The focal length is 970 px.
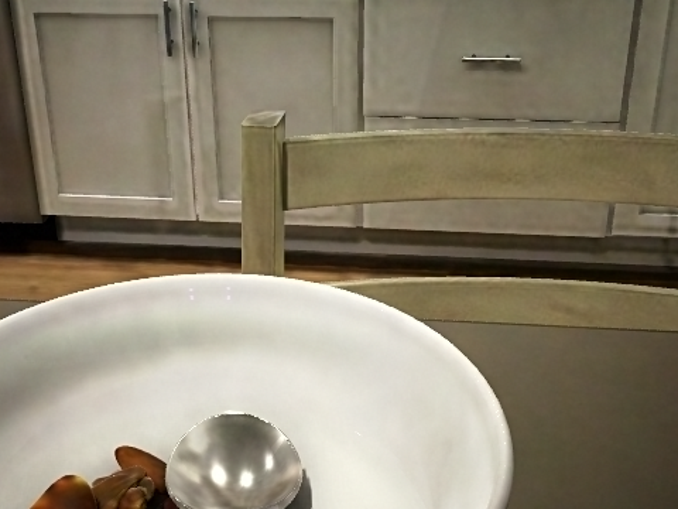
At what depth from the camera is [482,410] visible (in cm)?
25.2

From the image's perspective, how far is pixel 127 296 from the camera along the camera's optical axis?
307 mm

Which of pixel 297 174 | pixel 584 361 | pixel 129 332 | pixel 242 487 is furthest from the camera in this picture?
pixel 297 174

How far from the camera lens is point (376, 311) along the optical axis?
29.5cm

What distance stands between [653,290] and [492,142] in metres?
0.15

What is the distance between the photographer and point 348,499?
284 millimetres

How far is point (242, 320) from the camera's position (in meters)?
0.31

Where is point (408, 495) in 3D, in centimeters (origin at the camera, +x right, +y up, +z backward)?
(2.0, -6.9, -27.7)

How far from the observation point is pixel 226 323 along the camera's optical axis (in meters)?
0.31

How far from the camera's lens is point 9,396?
28.6 cm

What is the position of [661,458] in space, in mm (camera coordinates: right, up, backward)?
(113, -72, -344)

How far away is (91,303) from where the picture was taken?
0.30m

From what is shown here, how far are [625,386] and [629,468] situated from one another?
0.170 ft

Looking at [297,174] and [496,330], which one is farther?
[297,174]

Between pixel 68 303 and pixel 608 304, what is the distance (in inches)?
17.38

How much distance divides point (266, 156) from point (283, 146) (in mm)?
22

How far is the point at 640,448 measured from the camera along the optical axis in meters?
0.35

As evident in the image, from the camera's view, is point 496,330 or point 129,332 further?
point 496,330

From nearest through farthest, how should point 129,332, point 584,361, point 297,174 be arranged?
point 129,332 < point 584,361 < point 297,174

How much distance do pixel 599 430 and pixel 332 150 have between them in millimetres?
297

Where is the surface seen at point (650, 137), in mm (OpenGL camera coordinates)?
(195, 73, -615)

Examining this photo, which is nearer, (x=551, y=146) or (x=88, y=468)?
(x=88, y=468)

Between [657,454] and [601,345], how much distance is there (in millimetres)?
73
